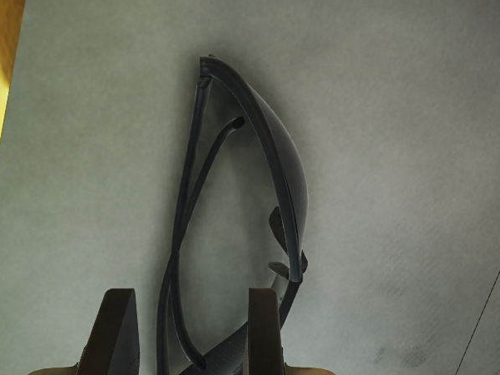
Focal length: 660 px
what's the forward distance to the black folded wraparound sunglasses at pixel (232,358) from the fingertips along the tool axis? 81 mm.
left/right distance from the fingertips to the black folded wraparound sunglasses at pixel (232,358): Right 7 mm.
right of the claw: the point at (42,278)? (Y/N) N.
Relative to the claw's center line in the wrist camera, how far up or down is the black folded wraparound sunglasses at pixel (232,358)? Down 71 mm.
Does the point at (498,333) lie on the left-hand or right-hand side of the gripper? Right.
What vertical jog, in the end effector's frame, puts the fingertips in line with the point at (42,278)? Down 32 mm.
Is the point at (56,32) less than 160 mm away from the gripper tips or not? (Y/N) Y.
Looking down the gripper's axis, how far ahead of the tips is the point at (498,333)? 132 mm.
